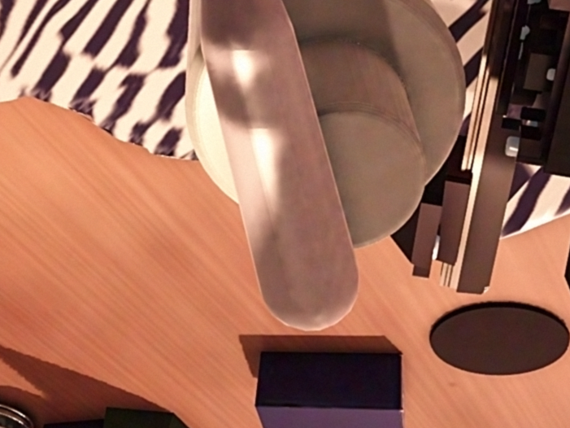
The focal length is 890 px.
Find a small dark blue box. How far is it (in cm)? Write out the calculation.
Location: (292, 382)
Endpoints: (255, 398), (404, 399)
Size in the image = sqrt((404 - 255)^2 + (399 - 398)^2) = 149 px
Real size ≈ 10.6 cm
Distance from the camera = focal length * real size / size in the image = 890 * 10.6 / 149 = 63.3 cm
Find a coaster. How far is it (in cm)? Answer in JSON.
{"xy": [519, 327], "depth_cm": 59.4}
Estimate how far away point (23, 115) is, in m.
0.496
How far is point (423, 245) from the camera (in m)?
0.261
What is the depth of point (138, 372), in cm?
71.4
